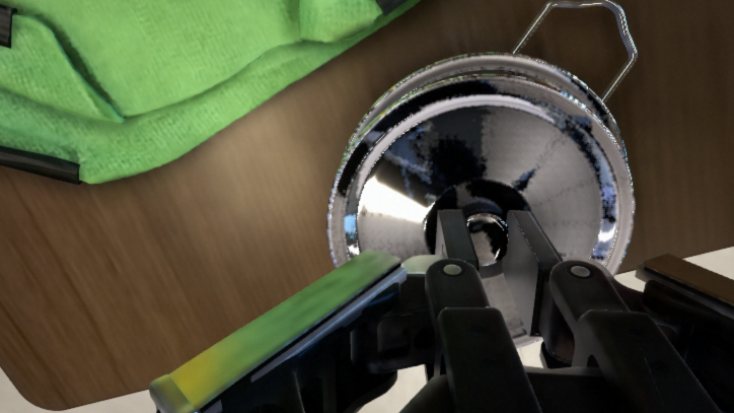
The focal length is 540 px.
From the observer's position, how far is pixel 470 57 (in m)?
0.165

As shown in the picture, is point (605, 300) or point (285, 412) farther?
point (605, 300)

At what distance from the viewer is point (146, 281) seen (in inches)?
9.42

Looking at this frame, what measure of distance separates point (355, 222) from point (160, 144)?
0.088 m

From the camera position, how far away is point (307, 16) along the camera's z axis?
0.176 meters

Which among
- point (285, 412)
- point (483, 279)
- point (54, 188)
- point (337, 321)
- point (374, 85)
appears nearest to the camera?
point (285, 412)

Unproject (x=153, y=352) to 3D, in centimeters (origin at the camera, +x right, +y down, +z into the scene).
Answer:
(-10.2, 7.0, 25.5)

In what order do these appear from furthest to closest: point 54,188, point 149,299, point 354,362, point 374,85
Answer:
point 149,299
point 54,188
point 374,85
point 354,362

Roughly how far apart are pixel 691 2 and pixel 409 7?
9.9 cm

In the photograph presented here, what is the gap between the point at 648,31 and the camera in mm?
190

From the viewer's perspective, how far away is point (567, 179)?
167mm

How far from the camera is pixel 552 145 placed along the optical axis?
16.4 centimetres

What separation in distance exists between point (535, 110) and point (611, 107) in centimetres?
6.0

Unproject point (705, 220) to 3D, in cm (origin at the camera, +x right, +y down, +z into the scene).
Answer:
(13.9, 0.6, 21.9)

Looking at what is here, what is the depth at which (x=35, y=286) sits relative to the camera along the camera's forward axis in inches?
9.53

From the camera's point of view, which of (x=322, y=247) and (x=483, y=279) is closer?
(x=483, y=279)

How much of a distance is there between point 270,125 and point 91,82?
6.6cm

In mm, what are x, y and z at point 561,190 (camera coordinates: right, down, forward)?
(61, -5, 168)

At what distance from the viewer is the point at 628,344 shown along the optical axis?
0.090 meters

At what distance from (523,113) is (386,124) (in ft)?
0.136

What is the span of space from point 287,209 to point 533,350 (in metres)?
1.015

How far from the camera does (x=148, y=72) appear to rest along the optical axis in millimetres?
196

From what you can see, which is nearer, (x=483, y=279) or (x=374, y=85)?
(x=483, y=279)
